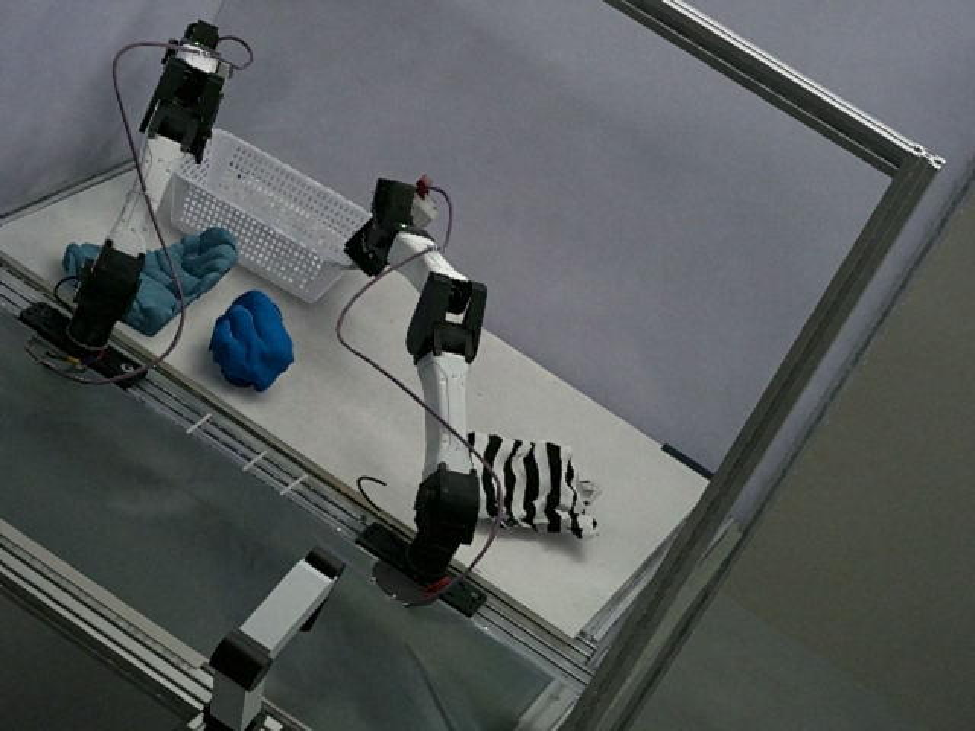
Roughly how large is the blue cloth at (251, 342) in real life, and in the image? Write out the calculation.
Actual size ≈ 12.6 cm
Edge pixels: (224, 315), (281, 372)
Size in pixels = √((281 − 224)² + (372 − 315)²) = 81 px
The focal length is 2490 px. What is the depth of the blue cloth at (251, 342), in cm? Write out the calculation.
Distance from the camera = focal length × actual size / size in pixels = 2490 × 12.6 / 81 = 387.3 cm
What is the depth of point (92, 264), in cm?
363.8
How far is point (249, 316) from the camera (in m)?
3.765
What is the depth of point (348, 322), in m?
4.129
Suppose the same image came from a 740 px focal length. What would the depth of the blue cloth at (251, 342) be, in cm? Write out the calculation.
Distance from the camera = focal length × actual size / size in pixels = 740 × 12.6 / 81 = 115.1 cm
